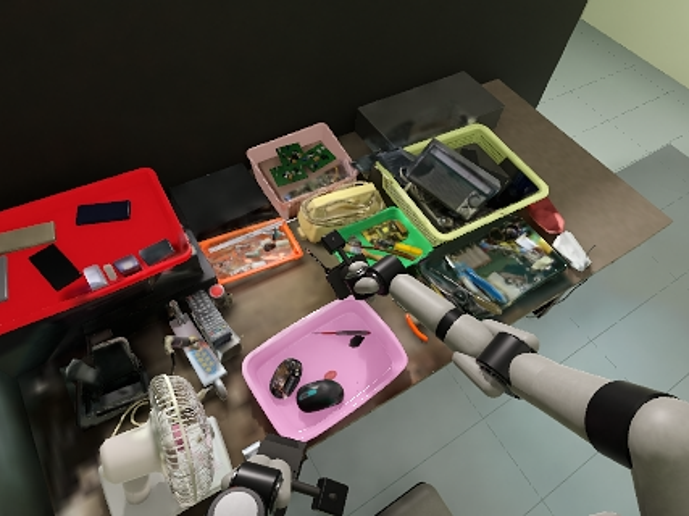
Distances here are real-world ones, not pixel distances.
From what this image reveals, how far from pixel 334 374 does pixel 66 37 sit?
812 millimetres

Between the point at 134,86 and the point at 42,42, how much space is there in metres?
0.174

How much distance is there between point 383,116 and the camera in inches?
53.46

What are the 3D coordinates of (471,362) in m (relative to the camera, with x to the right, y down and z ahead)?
(0.202, 0.164, 0.729)

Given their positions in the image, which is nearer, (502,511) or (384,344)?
(384,344)

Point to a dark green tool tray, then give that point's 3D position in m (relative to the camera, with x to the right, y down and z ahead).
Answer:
[475, 257], at (0.337, -0.002, 1.188)

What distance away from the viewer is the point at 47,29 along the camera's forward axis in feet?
2.695

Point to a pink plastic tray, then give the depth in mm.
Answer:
(362, 371), 1005 mm

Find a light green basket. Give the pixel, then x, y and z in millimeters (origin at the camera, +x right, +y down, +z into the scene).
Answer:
[497, 155], at (445, -297, 1336)

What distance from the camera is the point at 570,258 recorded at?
3.878 ft

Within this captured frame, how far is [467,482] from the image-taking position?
5.051 feet

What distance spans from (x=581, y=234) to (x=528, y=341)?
0.714 m

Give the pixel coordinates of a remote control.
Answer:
(213, 321)

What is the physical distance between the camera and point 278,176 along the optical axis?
4.013 ft

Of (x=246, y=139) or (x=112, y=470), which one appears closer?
(x=112, y=470)

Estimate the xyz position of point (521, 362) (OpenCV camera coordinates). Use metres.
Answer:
(0.251, 0.147, 0.649)

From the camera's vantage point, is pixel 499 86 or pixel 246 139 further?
pixel 499 86

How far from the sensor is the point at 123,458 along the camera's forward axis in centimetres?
67.7

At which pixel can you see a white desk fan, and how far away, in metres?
(149,457), 0.690 metres

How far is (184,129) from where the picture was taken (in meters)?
1.119

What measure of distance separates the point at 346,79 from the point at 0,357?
3.318ft

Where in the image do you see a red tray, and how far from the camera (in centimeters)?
(107, 247), 94.9 centimeters

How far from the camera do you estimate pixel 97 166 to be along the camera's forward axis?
1.068 meters
